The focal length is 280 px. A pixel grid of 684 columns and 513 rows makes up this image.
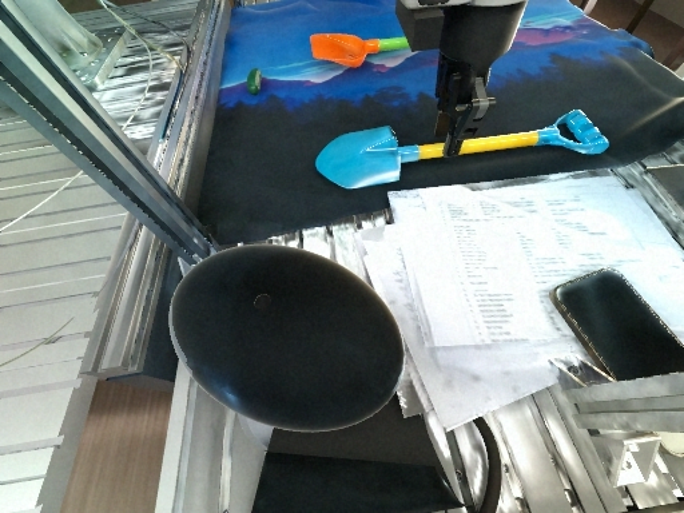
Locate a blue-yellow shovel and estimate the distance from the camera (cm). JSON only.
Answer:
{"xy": [356, 162], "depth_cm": 40.7}

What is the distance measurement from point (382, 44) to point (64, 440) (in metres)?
0.731

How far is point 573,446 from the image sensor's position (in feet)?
0.783

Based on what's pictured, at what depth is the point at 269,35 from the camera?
2.287 feet

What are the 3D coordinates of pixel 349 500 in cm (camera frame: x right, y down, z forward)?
(0.6, 19.1, 22.2)

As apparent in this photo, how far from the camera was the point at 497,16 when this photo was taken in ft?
0.835

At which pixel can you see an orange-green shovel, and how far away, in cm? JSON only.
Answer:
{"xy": [326, 46], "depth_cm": 58.2}

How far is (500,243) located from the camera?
332 millimetres

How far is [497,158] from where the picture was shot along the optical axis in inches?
16.47

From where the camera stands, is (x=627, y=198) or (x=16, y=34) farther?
(x=627, y=198)

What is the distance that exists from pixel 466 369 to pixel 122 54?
2.588 ft

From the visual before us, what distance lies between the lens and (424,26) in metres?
0.250

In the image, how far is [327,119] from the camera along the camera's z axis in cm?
50.1

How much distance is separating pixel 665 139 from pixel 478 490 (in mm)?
535

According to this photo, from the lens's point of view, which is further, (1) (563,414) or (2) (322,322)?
(1) (563,414)

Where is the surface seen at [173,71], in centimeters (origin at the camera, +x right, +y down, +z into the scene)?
(-29.5, -32.3, 49.4)

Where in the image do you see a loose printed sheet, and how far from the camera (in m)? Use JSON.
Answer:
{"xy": [446, 370], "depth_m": 0.257}

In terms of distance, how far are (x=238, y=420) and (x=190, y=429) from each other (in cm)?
5.4

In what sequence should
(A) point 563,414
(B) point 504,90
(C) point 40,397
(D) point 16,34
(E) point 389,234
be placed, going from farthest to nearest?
1. (B) point 504,90
2. (E) point 389,234
3. (A) point 563,414
4. (C) point 40,397
5. (D) point 16,34

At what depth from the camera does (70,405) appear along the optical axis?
220 mm
